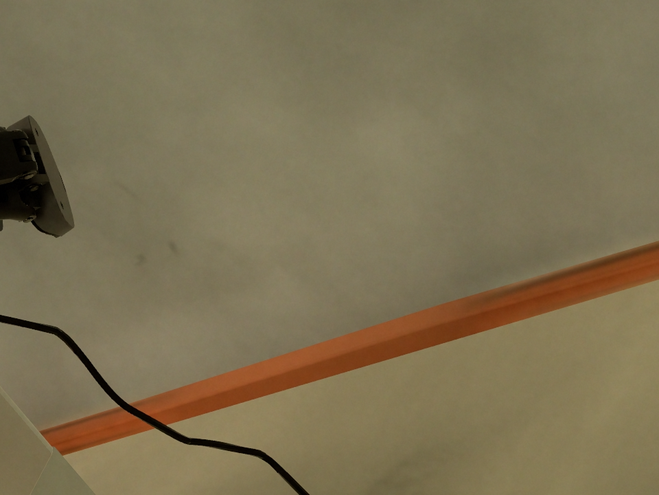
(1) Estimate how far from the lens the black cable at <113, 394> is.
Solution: Roughly 1.35 m.
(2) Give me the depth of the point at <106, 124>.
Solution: Looks like 1.55 m.
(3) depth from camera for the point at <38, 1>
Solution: 1.50 m, roughly.
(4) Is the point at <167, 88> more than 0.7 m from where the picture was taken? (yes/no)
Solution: yes
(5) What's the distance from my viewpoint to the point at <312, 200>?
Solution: The camera is 1.53 m from the point at <312, 200>.
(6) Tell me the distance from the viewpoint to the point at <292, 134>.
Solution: Close to 1.50 m.
